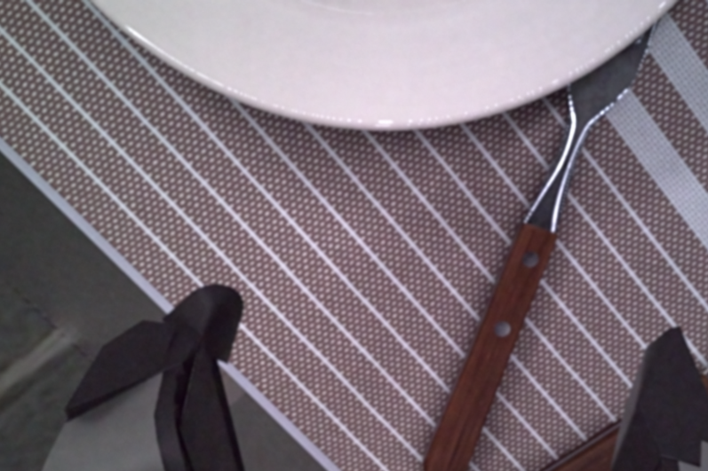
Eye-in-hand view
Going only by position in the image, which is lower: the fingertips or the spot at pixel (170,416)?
The spot at pixel (170,416).
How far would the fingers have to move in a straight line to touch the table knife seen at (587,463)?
145 mm.
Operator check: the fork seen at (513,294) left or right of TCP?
Right.
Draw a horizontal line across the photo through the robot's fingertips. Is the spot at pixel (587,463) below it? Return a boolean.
True.
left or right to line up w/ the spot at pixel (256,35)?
Left.
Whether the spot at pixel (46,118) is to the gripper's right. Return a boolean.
False
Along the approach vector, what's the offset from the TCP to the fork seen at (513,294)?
79 mm.
